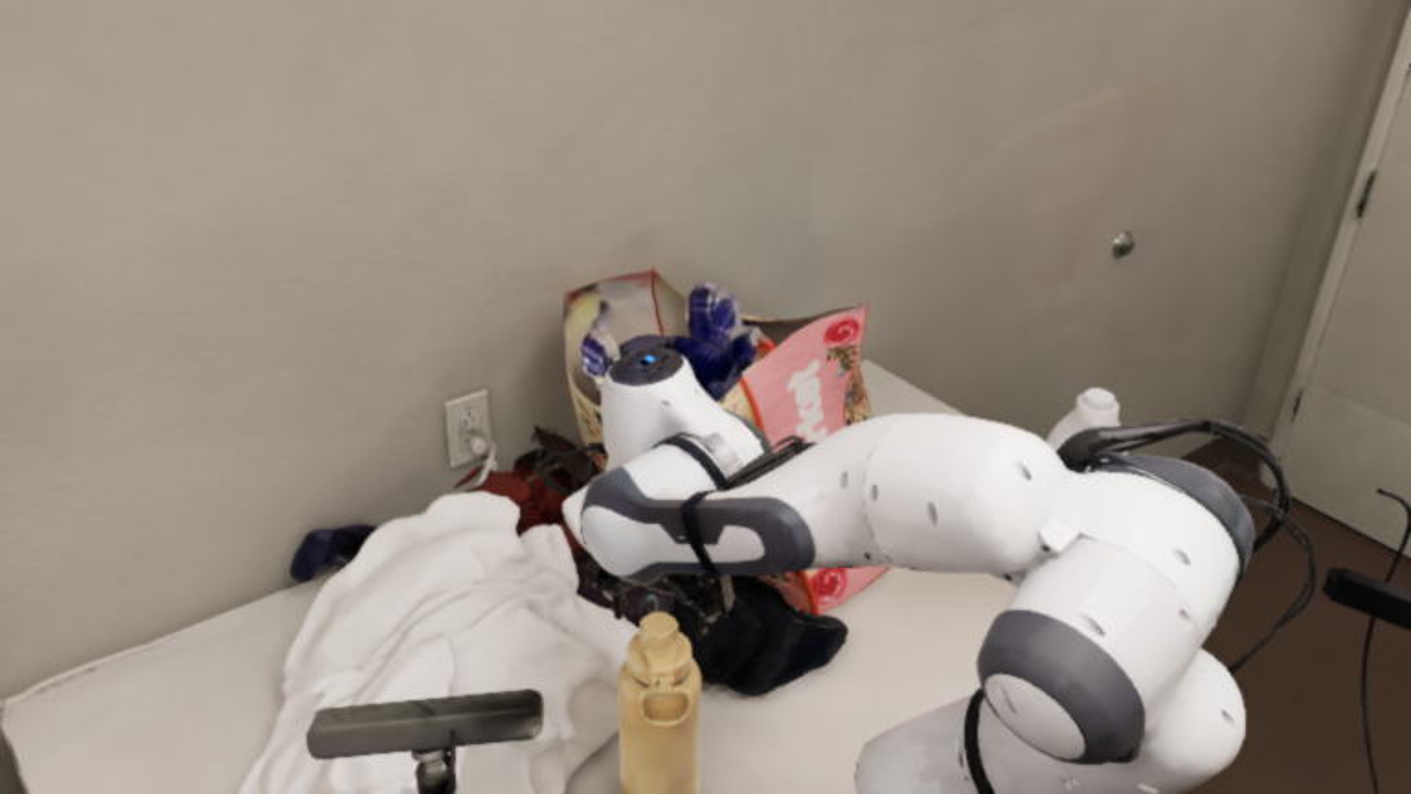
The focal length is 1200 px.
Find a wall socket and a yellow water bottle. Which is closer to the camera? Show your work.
Wall socket: pixel (469, 421), depth ~ 177.6 cm
Yellow water bottle: pixel (645, 714), depth ~ 126.3 cm
Comparison: 126.3 < 177.6
Answer: yellow water bottle
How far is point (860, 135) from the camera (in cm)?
204.8
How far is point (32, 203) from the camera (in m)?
1.298
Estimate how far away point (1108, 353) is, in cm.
291.3
